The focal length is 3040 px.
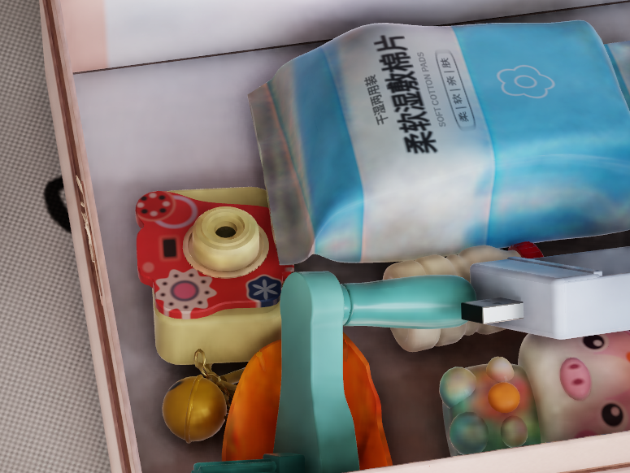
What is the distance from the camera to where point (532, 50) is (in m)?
0.911

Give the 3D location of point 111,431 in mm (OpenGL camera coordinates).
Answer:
(-56, -54, -838)

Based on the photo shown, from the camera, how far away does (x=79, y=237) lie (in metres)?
0.874

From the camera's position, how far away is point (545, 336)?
0.854 m

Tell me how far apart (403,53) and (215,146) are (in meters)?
0.071

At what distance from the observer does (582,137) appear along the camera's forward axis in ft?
2.893

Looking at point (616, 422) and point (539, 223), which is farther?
point (539, 223)

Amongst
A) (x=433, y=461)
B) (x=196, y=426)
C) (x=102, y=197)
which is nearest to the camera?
(x=433, y=461)

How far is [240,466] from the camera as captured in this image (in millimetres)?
834

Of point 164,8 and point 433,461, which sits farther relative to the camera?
point 164,8

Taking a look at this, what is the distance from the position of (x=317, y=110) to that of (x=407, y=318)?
78mm

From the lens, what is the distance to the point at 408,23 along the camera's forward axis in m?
0.961

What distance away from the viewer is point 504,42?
0.912 m

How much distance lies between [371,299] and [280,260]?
37 mm

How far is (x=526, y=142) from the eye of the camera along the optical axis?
87.8cm

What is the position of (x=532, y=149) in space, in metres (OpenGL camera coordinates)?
(0.063, 0.025, -0.877)

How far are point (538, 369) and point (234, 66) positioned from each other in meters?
0.165
